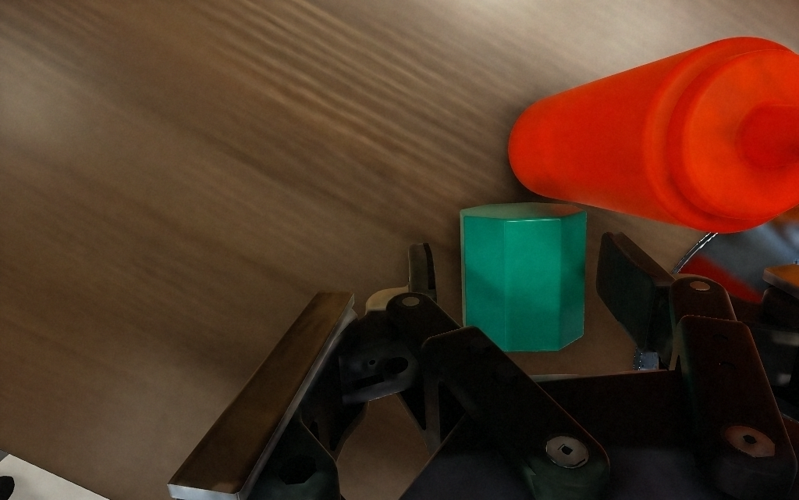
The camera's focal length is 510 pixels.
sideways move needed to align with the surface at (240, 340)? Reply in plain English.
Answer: The lateral offset of the surface at (240, 340) from the gripper fingertips is 9.7 cm left.
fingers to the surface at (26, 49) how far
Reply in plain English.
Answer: The distance from the fingertips to the surface at (26, 49) is 17.7 cm.
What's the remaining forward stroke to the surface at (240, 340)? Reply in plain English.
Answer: The gripper's remaining advance to be level with the surface at (240, 340) is 0.6 cm.
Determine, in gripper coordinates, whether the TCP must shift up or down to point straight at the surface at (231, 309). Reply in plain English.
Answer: For pointing at the surface at (231, 309), the required vertical shift in the gripper's frame is down.
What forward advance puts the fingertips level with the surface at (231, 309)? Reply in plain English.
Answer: Measured along the approach axis, the fingertips are short of the surface at (231, 309) by 0.9 cm.
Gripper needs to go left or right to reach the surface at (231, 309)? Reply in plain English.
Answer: With the gripper as reference, the surface at (231, 309) sits to the left.
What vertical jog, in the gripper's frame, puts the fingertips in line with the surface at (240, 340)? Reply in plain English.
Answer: For the arm to point straight at the surface at (240, 340), its up/down shift in gripper coordinates is 3.6 cm down.
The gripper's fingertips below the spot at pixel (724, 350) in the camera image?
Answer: No.
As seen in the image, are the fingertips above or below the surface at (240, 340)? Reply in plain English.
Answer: The fingertips appear above the surface at (240, 340) in the image.
